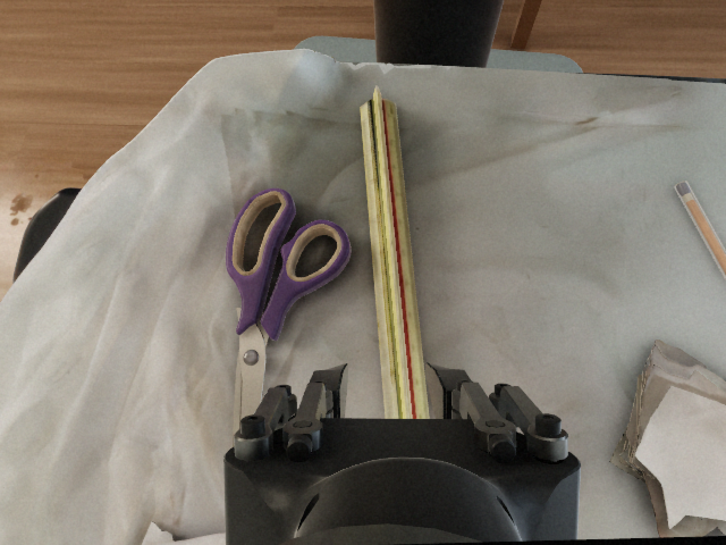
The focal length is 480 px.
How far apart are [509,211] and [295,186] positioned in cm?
14.4

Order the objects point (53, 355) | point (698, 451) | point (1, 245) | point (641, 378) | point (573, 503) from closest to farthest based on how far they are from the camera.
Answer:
1. point (573, 503)
2. point (698, 451)
3. point (641, 378)
4. point (53, 355)
5. point (1, 245)

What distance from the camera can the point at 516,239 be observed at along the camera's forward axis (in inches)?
11.99

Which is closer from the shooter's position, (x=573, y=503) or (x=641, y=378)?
(x=573, y=503)

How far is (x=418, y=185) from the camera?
31.9 cm

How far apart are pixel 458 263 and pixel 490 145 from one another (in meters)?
0.09

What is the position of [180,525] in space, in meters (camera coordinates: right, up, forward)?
(-0.103, -0.143, 0.270)

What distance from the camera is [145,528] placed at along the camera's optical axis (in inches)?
10.64

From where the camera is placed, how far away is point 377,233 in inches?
12.00

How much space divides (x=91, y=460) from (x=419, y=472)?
0.27 m

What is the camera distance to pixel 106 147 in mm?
1199

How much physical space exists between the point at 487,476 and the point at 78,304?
0.905ft

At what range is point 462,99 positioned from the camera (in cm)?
33.6

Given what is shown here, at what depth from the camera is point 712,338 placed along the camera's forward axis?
0.28m

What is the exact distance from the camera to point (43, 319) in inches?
11.75

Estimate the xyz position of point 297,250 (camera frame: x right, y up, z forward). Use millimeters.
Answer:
(-41, 14, 298)

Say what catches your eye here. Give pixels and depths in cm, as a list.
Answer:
- orange pencil (712, 242): 28.8 cm
- purple handled scissors (246, 377): 28.2 cm
- yellow triangular ruler (378, 131): 31.2 cm

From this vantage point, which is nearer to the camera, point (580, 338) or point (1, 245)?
point (580, 338)
